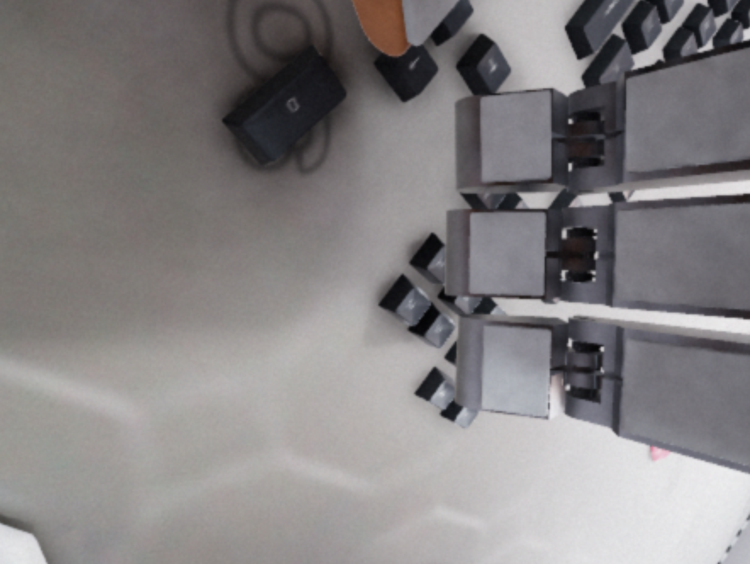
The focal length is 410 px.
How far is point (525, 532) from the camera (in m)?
0.317
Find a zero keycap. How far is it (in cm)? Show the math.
Location: (267, 111)
Opposite edges: (242, 144), (330, 69)
Size in the image = √((330 − 242)² + (144 − 69)²) = 116 px
Actual size ≈ 3.5 cm
Distance = focal length × actual size / size in the image = 410 × 3.5 / 116 = 12.4 cm
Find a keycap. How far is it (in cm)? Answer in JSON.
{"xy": [610, 5], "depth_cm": 17.6}
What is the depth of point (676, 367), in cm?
10.6
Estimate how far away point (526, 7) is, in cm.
16.3
